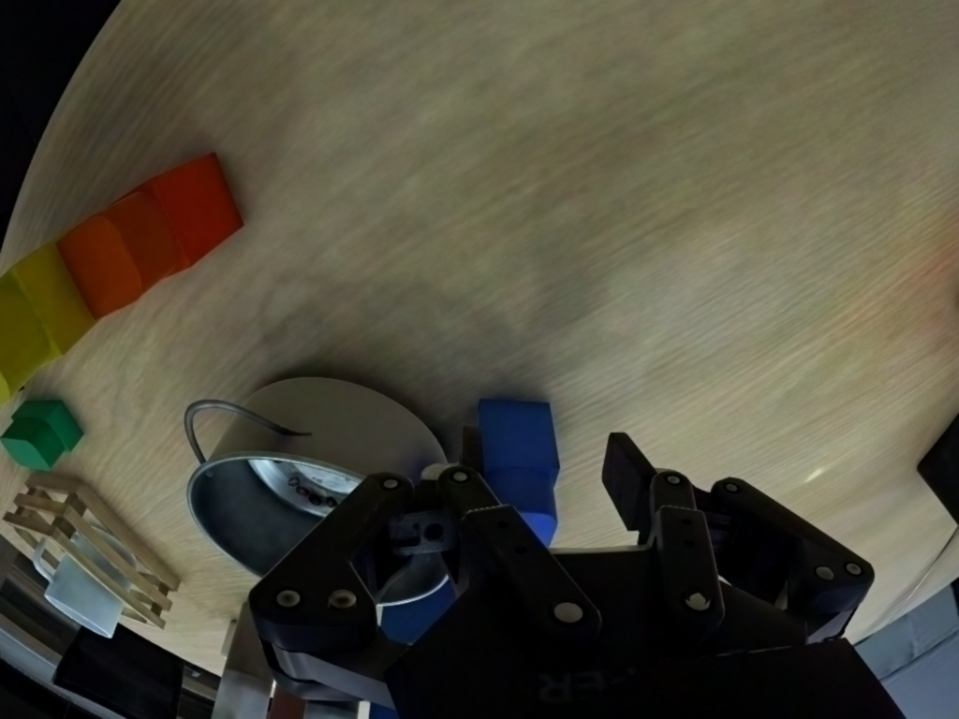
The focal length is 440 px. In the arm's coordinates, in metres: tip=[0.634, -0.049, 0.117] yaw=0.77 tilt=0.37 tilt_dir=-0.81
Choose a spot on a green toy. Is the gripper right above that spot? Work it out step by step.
Green toy: pixel (35, 441)
Spot straight below the gripper: (536, 400)
Gap right in the image ≈ -0.303 m
Gap up in the image ≈ -0.038 m
Image right, in the arm's axes = (cos(yaw), sin(yaw)) = (cos(0.77), sin(0.77)) = (0.718, 0.696)
Image up, in the arm's axes = (-sin(yaw), cos(yaw)) = (-0.696, 0.718)
Move = gap right * image right + gap up * image up = -0.303 * (0.718, 0.696) + (-0.038) * (-0.696, 0.718) = (-0.191, -0.238) m
New position = tip + move = (0.634, -0.049) + (-0.191, -0.238) = (0.443, -0.287) m
Distance to move = sqrt((-0.191)^2 + (-0.238)^2) = 0.305 m
Lined up (within 0.02 m)? 0.305 >= 0.02, so no
